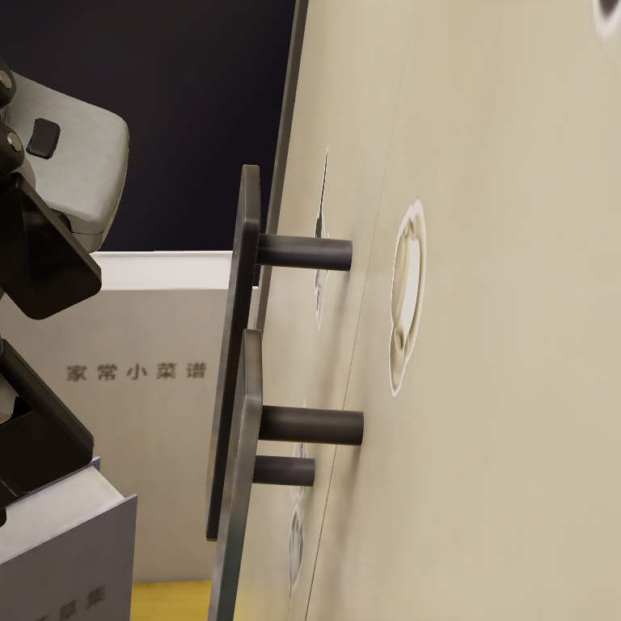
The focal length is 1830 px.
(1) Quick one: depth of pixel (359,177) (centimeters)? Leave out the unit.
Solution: 55.2
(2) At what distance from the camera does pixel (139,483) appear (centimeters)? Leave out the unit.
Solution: 113.5
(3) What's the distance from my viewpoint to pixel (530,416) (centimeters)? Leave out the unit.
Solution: 30.2
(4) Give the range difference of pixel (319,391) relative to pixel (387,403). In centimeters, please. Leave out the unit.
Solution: 15.8
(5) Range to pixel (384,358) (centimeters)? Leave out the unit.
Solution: 47.3
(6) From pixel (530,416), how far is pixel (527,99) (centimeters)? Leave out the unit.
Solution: 5.7
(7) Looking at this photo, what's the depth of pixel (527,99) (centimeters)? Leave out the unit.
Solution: 32.0
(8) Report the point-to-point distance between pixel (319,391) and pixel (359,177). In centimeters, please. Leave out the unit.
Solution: 9.6
